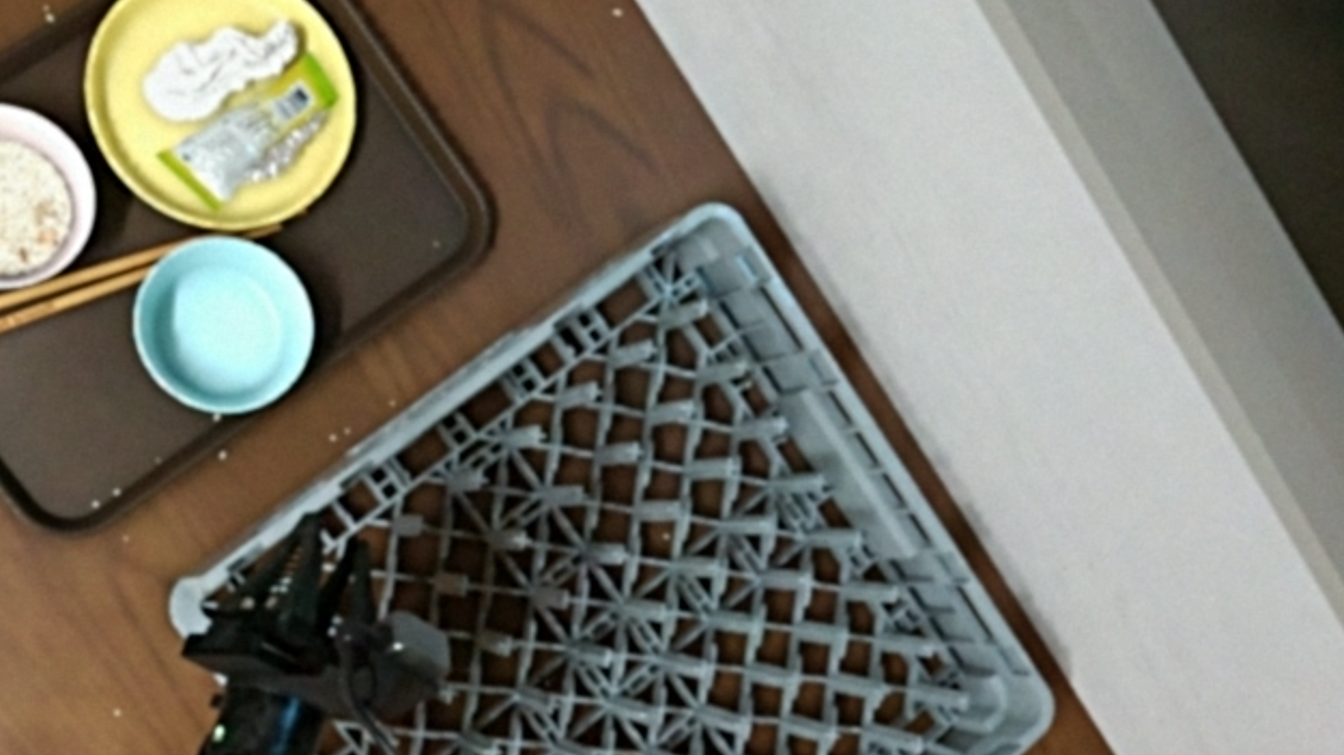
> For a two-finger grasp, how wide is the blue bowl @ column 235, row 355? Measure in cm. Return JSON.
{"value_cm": 12}
